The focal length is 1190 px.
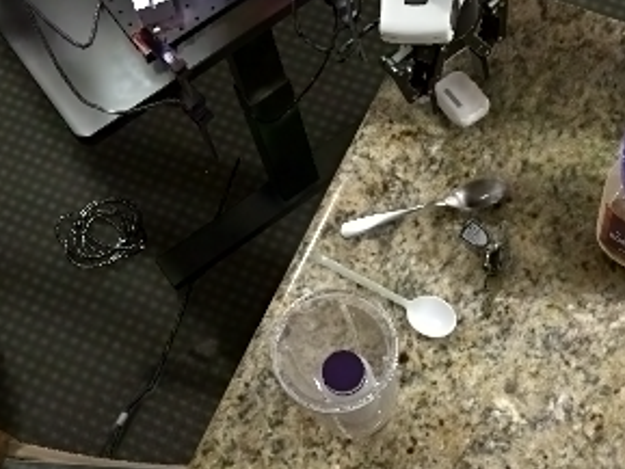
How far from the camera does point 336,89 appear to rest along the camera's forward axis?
240.7 centimetres

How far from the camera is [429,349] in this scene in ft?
3.816

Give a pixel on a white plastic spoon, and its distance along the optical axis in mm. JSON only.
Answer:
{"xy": [433, 320], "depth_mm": 1170}

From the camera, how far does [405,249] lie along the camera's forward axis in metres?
1.207

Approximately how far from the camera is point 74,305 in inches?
90.69

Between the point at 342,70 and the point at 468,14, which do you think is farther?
the point at 342,70

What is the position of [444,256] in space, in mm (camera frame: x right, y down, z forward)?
(133, 22, 1198)

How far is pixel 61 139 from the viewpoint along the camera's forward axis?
2.452m

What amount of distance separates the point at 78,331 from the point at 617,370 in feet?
4.488

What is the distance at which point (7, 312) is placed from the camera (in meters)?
2.318

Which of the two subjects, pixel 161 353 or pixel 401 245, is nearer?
pixel 401 245

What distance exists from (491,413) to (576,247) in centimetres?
19.0

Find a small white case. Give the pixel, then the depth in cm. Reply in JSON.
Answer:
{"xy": [459, 87], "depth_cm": 124.6}

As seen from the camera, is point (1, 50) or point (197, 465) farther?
point (1, 50)

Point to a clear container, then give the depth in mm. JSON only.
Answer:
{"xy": [301, 353], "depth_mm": 1071}

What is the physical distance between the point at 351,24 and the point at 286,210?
3.836 feet

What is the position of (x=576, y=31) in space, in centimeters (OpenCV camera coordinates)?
(28.4, -21.9, 127.6)

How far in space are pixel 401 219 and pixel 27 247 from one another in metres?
1.320

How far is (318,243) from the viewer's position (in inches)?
48.16

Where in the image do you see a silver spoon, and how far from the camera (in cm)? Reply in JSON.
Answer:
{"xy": [479, 199], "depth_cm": 121.4}

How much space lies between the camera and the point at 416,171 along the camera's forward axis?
4.065 ft
